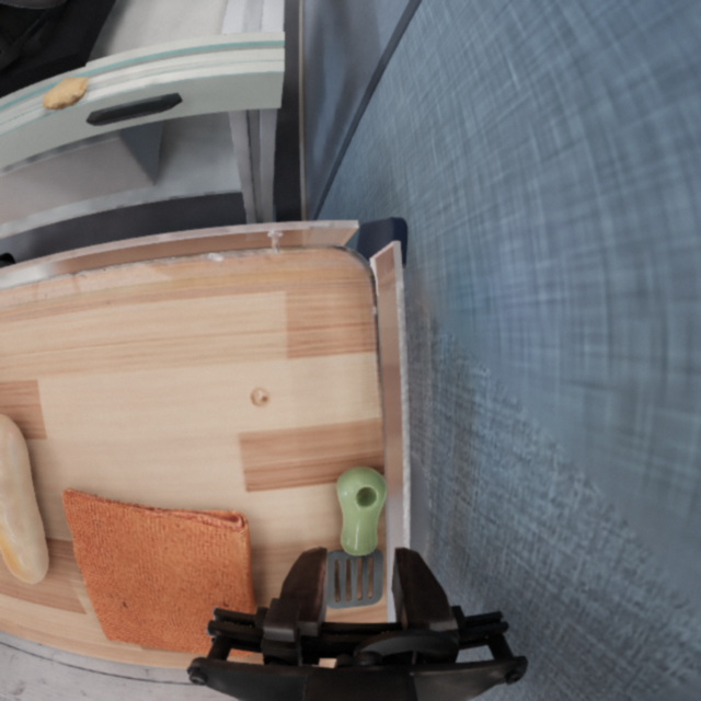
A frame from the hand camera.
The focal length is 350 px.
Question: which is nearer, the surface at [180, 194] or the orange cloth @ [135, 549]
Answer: the orange cloth @ [135, 549]

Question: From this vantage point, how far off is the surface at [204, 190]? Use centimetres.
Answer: around 44.0 cm

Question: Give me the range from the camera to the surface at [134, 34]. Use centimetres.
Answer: around 15.5 cm

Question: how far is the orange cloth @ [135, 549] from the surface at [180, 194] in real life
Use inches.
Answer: around 18.4 in

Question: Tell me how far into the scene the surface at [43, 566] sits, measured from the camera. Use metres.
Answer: around 0.111 m

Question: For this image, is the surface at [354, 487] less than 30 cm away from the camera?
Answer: yes

